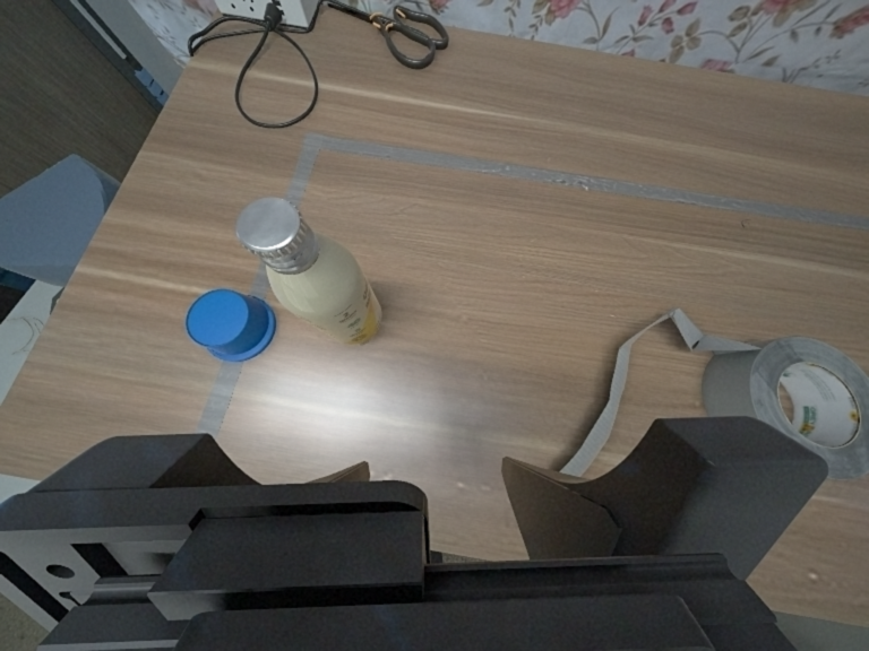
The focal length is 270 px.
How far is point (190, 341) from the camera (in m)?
0.301
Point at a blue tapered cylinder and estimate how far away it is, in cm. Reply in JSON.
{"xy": [237, 329], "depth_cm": 27.2}
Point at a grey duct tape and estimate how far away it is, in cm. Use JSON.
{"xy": [832, 389], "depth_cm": 27.7}
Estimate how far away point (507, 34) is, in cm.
44.5
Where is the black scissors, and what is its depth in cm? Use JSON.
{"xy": [385, 29], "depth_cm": 41.4}
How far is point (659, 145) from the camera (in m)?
0.394
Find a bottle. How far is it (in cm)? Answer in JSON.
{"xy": [340, 286], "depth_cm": 18.5}
